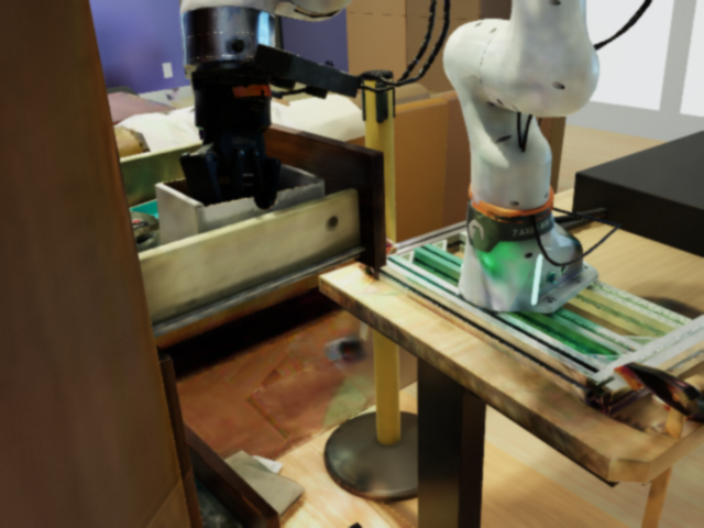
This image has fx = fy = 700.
The point at (x=218, y=322) appears at a camera distance of 2.2 m.
The camera sees the point at (x=255, y=469) at a depth of 1.9 m.
A string stretched from the point at (x=79, y=26) to the point at (x=424, y=156) would measure 2.1 m.
The camera is separated from the point at (x=175, y=129) by 1.9 m.
